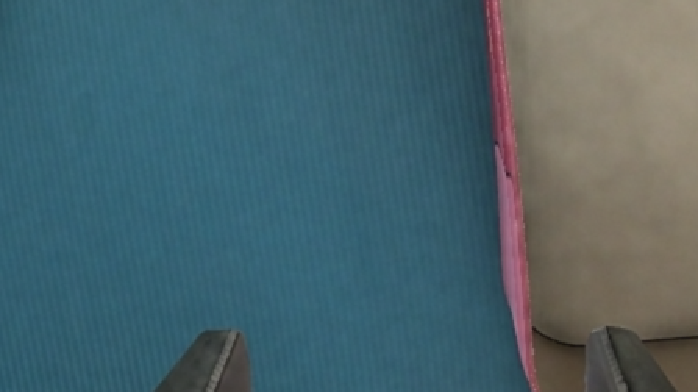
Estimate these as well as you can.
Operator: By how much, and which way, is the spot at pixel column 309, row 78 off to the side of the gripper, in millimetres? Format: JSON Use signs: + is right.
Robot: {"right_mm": -32}
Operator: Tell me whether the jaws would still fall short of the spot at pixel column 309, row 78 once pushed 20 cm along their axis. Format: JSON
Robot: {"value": false}
